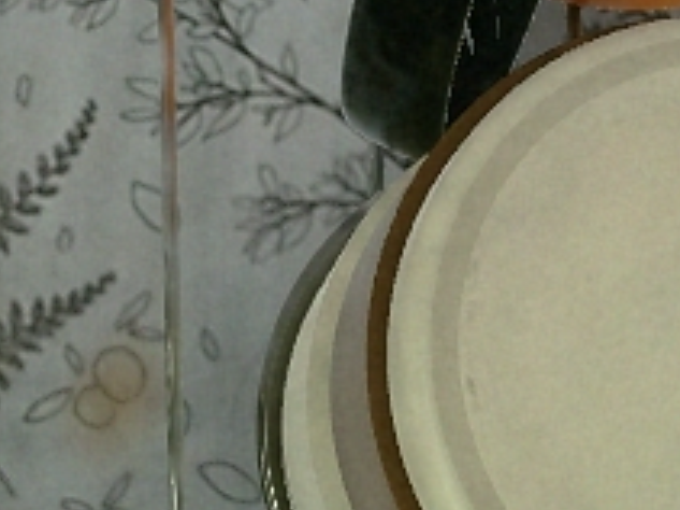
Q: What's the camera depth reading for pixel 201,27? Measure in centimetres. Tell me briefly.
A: Pixel 201,27 appears at a camera distance of 29.8 centimeters.
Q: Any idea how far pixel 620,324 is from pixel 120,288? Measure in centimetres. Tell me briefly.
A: Going straight from pixel 620,324 to pixel 120,288 covers 13.9 centimeters.
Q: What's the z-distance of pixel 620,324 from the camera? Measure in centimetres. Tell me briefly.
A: Judging by eye, pixel 620,324 is 16.7 centimeters from the camera.
